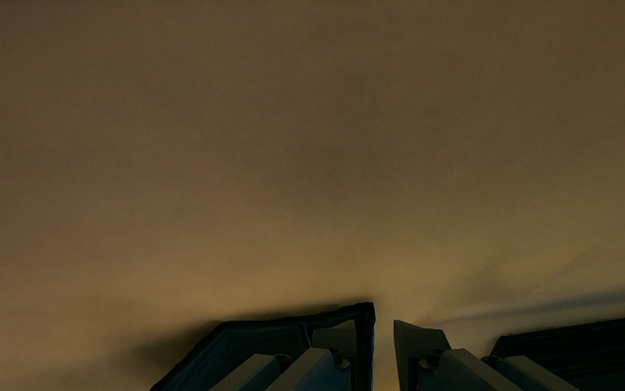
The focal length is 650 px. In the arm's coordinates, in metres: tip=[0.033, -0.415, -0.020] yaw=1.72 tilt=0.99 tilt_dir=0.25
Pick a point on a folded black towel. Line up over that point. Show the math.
Folded black towel: at (615, 346)
Going straight down, the gripper lands at: (353, 217)
Gap right in the image ~ 0.180 m
Gap up in the image ~ -0.224 m
Image right, in the arm's axes = (cos(yaw), sin(yaw)) = (cos(1.72), sin(1.72)) = (-0.149, 0.989)
Image up, in the arm's axes = (-sin(yaw), cos(yaw)) = (-0.989, -0.149)
Move = gap right * image right + gap up * image up = 0.180 * (-0.149, 0.989) + (-0.224) * (-0.989, -0.149) = (0.195, 0.211) m
New position = tip + move = (0.033, -0.415) + (0.195, 0.211) = (0.228, -0.204) m
Length of the move = sqrt(0.195**2 + 0.211**2) = 0.287 m
Lined up before the move (within 0.02 m)? 0.287 >= 0.02, so no
